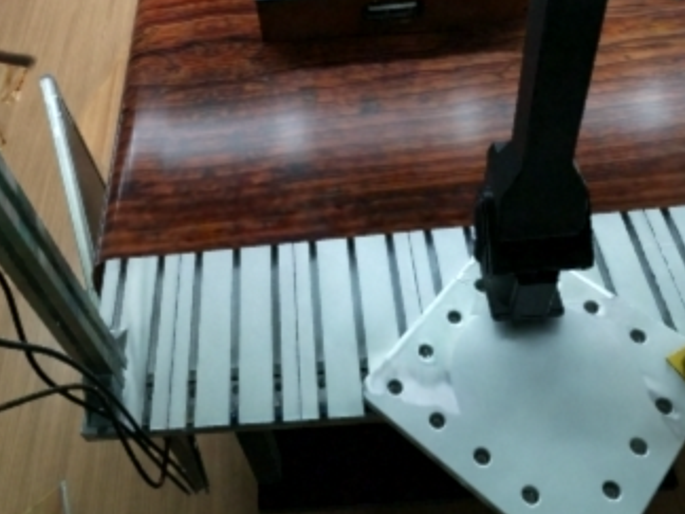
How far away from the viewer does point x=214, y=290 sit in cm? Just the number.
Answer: 72.9
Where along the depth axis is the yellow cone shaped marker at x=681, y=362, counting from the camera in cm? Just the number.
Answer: 65.1
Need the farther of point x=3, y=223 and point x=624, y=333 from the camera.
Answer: point x=624, y=333
